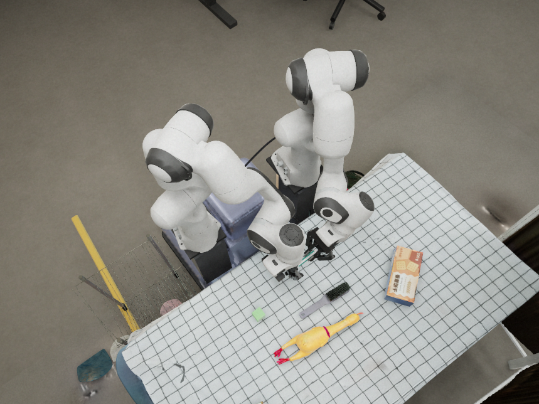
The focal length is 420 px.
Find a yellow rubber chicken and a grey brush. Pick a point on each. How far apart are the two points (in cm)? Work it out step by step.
Yellow rubber chicken: at (304, 341), depth ≈ 142.6 cm
Grey brush: at (340, 288), depth ≈ 152.3 cm
Gap in the image plane ≈ 22.1 cm
Depth gap = 152.3 - 142.6 = 9.7 cm
Total distance = √(gap in the image plane² + depth gap²) = √(22.1² + 9.7²) = 24.1 cm
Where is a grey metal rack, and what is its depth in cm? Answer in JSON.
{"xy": [149, 238], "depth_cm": 185.9}
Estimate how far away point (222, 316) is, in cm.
155.0
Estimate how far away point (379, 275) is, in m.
1.564
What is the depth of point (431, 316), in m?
1.488
